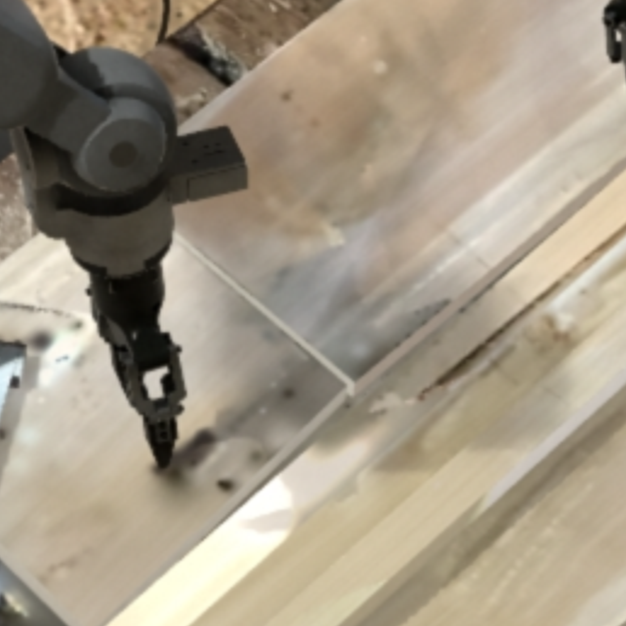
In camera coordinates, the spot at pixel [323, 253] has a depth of 3.89 metres.
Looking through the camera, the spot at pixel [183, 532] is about 3.75 metres away.
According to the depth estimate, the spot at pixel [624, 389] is 3.82 metres from the camera.
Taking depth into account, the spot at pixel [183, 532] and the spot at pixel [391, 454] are 0.16 metres apart.
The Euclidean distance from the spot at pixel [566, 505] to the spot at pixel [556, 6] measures 0.45 metres.
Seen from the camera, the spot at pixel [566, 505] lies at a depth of 3.76 metres.
